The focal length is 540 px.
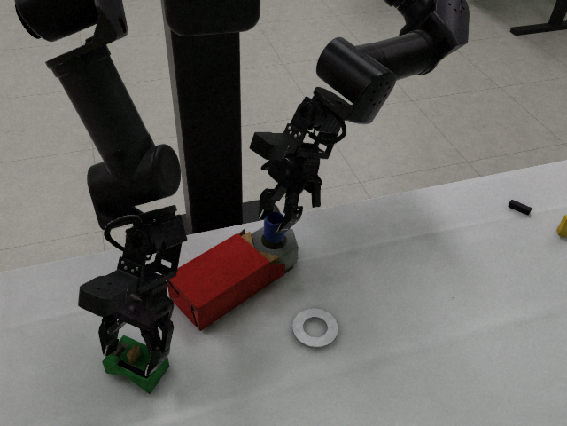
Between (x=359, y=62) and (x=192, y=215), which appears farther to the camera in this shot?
(x=192, y=215)

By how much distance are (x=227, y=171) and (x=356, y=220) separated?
1.596 feet

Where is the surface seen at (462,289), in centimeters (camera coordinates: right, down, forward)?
(34.7, 14.9, 104.9)

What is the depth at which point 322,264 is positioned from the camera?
108.2 cm

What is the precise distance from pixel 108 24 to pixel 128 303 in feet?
1.277

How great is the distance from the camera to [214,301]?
0.934m

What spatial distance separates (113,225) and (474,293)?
2.254 ft

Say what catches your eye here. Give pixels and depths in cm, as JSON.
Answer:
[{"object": "blue cylinder", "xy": [268, 232], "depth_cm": 101.2}, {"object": "washer", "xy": [312, 344], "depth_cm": 93.8}, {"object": "box", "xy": [228, 262], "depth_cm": 98.7}]

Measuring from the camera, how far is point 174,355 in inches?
36.26

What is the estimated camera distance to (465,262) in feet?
3.613

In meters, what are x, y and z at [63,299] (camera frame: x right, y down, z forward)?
(-0.407, 0.160, 0.997)

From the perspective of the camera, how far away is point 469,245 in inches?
44.74

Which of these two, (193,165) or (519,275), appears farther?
(193,165)

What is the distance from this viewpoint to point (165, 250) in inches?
33.45

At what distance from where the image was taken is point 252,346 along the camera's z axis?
93.9 cm

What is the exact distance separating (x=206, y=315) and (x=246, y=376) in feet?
0.414

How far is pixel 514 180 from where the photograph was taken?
1.299 metres

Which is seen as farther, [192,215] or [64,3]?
[192,215]
